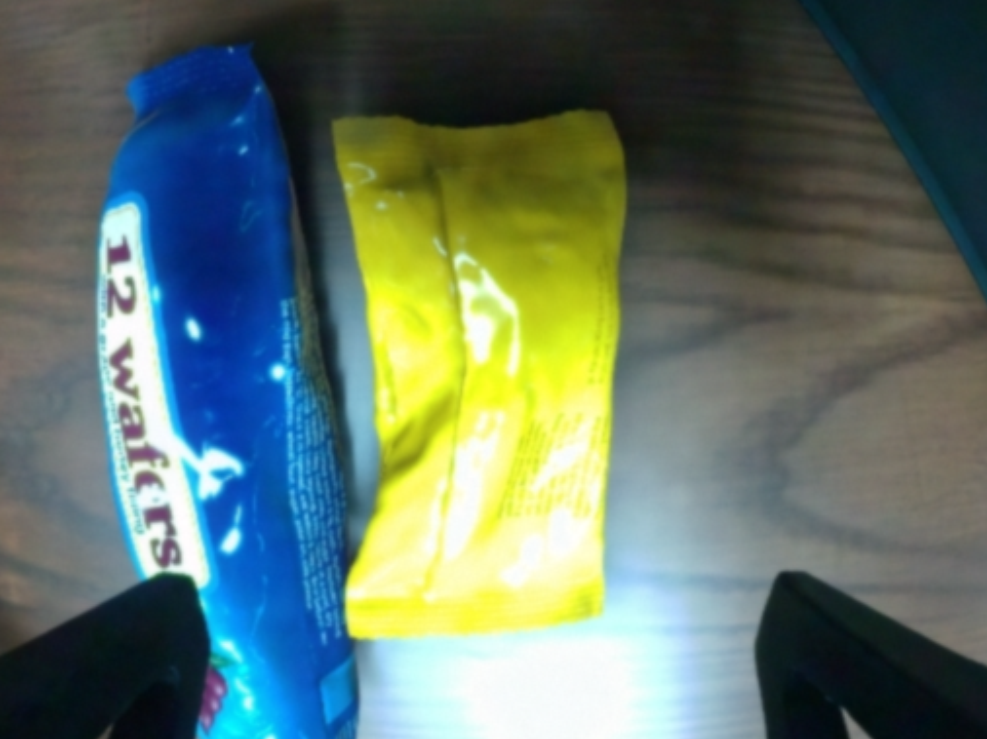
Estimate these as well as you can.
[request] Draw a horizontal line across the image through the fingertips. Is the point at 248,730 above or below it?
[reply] Below
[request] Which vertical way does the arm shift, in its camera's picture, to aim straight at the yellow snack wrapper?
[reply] Up
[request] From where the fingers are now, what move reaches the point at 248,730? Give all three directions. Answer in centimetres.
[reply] 5.5 cm to the left / 7.4 cm down / 3.6 cm forward
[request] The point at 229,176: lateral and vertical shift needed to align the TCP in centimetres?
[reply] 4.9 cm to the left / 4.5 cm up
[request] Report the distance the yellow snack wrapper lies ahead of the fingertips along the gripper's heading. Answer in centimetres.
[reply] Roughly 6.4 cm
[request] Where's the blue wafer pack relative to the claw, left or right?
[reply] Left
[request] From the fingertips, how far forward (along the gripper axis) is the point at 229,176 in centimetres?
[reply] Roughly 6.6 cm
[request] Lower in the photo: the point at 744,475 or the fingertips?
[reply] The fingertips
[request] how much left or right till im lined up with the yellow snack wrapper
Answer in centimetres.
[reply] 0.4 cm to the right
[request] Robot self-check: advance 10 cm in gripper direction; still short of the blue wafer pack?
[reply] No
